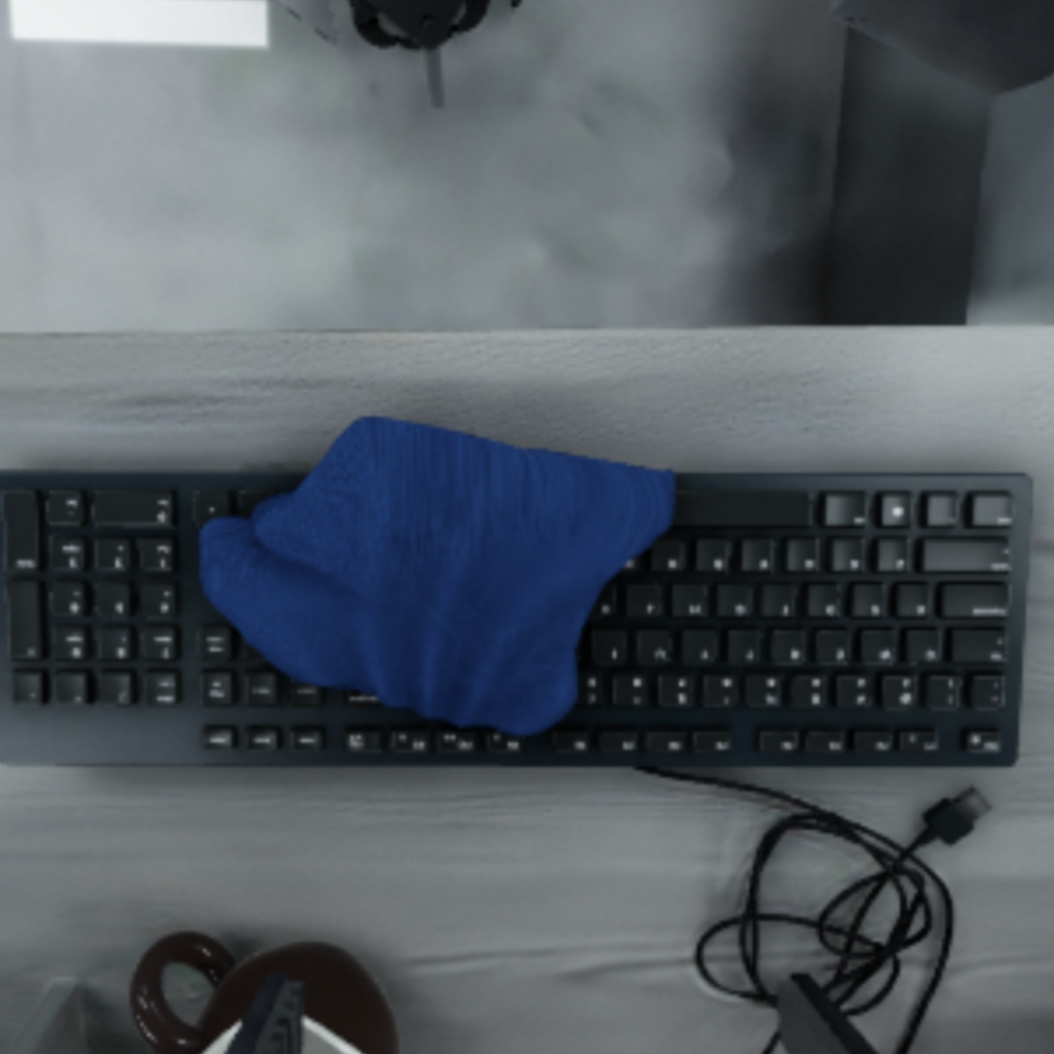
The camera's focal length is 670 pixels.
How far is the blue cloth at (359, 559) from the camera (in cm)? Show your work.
Real span: about 16.0 cm
Opposite edges: (199, 529), (594, 604)
Span in pixels = sqrt((594 - 199)^2 + (604 - 529)^2) = 402 px
Distance from the camera = focal length * real span / span in pixels = 670 * 16.0 / 402 = 26.7 cm
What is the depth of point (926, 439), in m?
0.30
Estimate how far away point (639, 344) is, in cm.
29.1
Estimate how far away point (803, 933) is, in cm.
34.5
